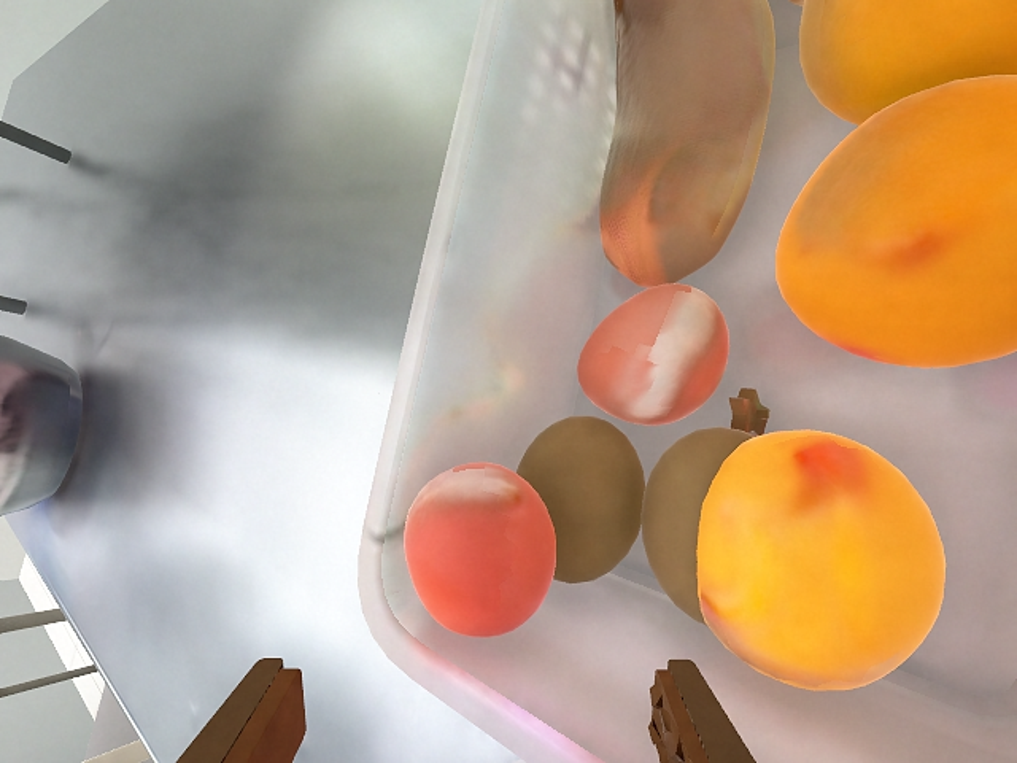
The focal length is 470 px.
[request] How wide is the tomato at (464, 569), for grasping purposes (m)? Tell me briefly.
[reply] About 0.040 metres, judging by the image.
[request] Which has more distance from the camera: the yellow-orange fruit at (850, 549) or the small potato at (671, 526)? Answer in a sentence.
[reply] The small potato is farther.
[request] Okay, the tomato at (464, 569) versus the brown root vegetable: which one's closer to the camera? Tell me briefly.
[reply] The tomato.
